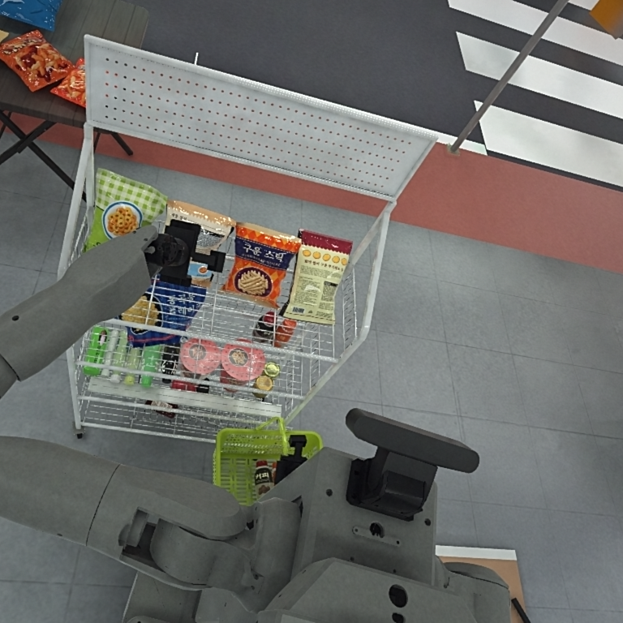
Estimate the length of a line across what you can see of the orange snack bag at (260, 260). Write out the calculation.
True span ≈ 20.2 cm
Endpoints: (249, 300), (270, 228)
Apparent span = √((270 − 249)² + (300 − 228)²) = 75 px
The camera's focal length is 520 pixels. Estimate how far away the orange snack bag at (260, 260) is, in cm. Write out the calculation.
Depth = focal length × true span / apparent span = 520 × 20.2 / 75 = 140.1 cm
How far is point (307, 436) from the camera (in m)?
1.699
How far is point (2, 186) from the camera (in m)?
2.393
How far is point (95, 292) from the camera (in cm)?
84.6
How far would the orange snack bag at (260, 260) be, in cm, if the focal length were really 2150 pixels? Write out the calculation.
Depth = focal length × true span / apparent span = 2150 × 20.2 / 75 = 579.1 cm
